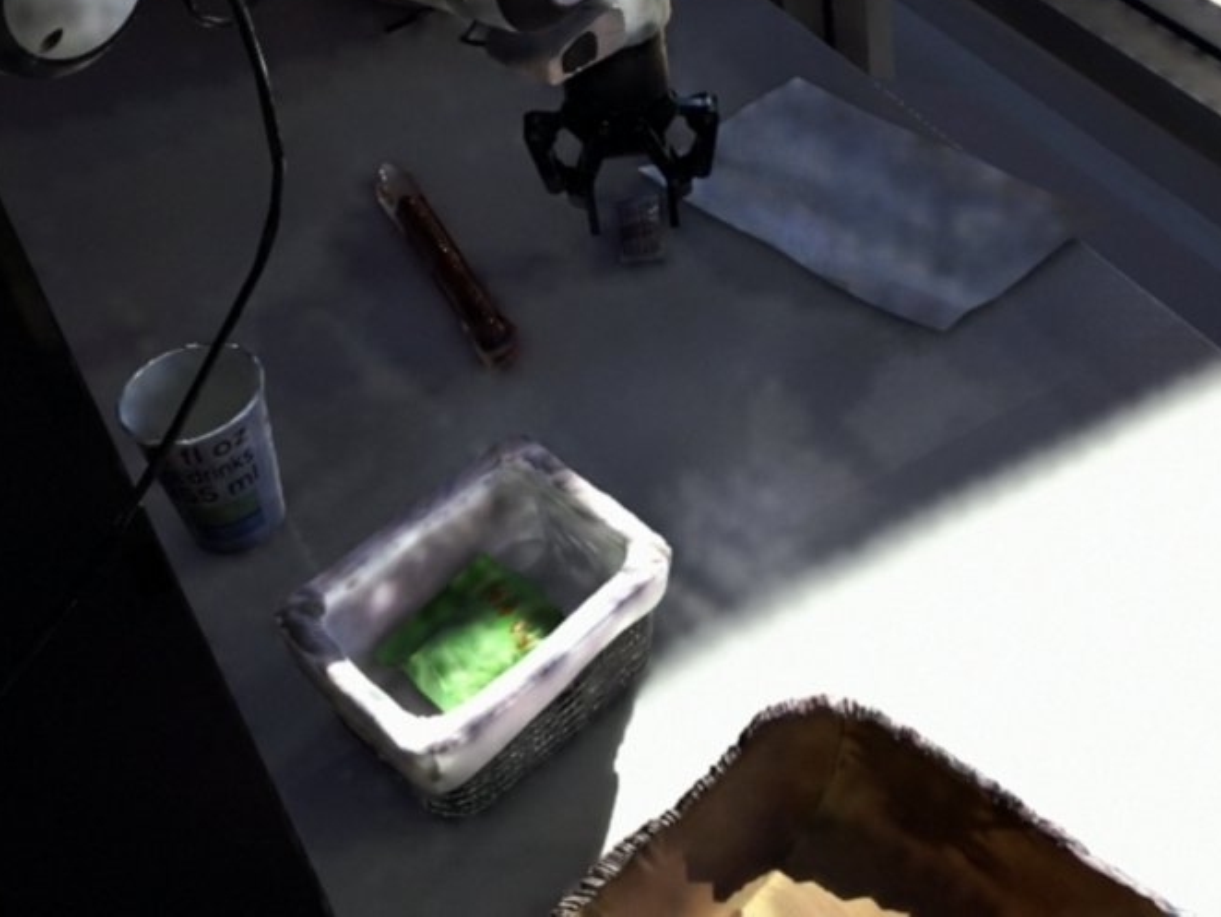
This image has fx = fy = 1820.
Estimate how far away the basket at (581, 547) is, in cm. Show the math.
Real size ≈ 18.8 cm
Edge pixels: (348, 731), (622, 507)
Apparent size = √((622 − 348)² + (731 − 507)²) = 354 px
Distance = focal length × real size ÷ apparent size = 1820 × 18.8 ÷ 354 = 96.7 cm
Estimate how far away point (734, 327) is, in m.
1.264
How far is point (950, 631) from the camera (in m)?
1.039
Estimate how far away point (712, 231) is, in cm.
135.2
